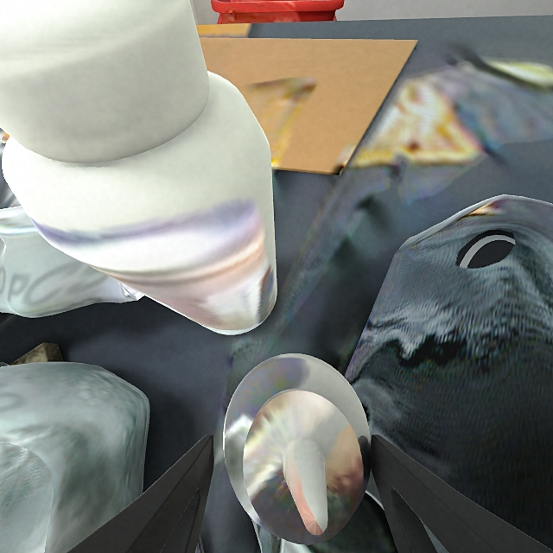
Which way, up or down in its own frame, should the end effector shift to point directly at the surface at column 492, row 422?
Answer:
down
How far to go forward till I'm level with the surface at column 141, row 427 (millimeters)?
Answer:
67 mm
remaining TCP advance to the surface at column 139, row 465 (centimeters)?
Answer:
5.9 cm
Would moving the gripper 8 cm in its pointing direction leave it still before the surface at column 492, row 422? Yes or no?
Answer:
no
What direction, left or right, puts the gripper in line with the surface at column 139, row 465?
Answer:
left
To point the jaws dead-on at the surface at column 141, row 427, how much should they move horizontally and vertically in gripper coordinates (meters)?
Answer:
left 0.106 m / down 0.050 m
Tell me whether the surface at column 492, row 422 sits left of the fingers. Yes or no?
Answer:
no
